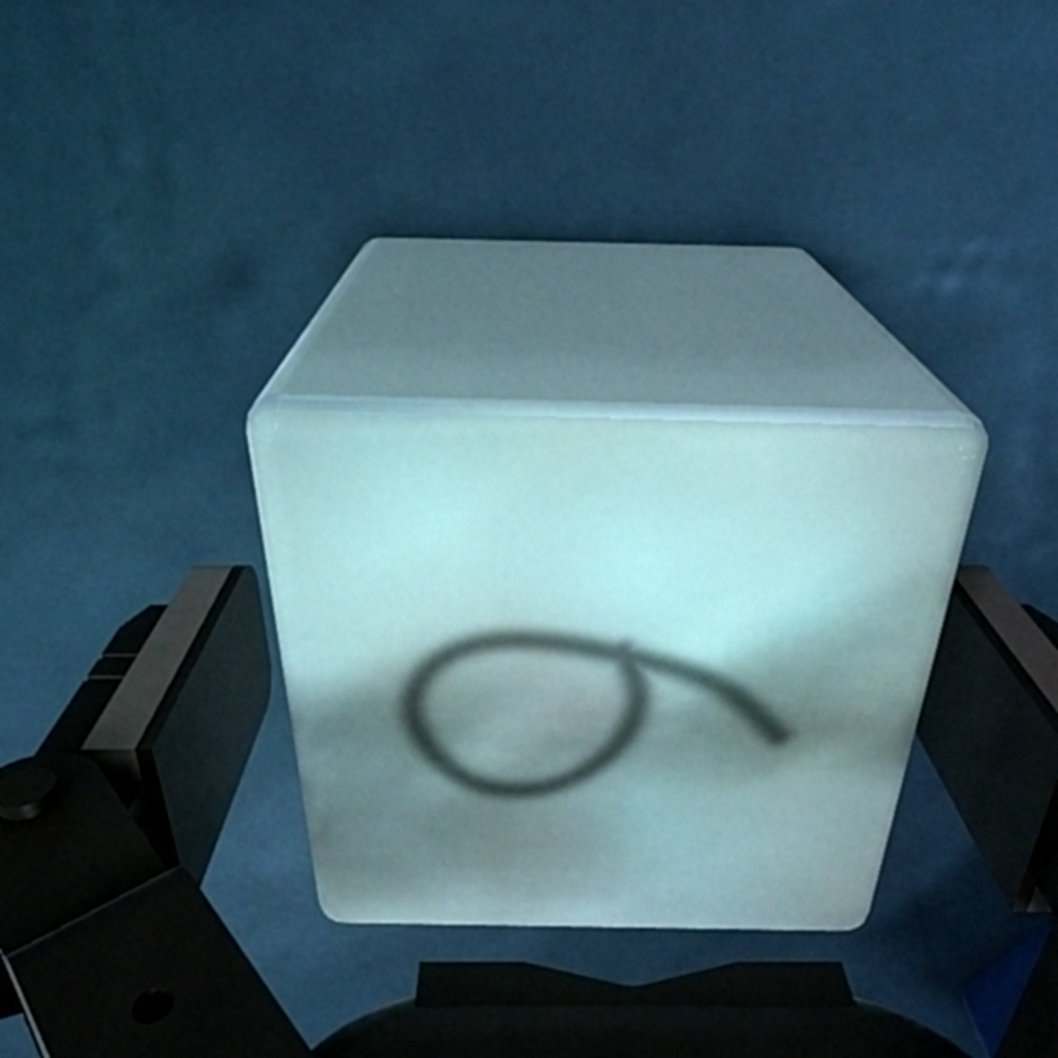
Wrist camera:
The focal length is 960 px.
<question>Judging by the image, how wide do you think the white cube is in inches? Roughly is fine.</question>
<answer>Close to 3 inches.</answer>
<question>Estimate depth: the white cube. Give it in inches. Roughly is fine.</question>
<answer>Its depth is about 4 inches.</answer>
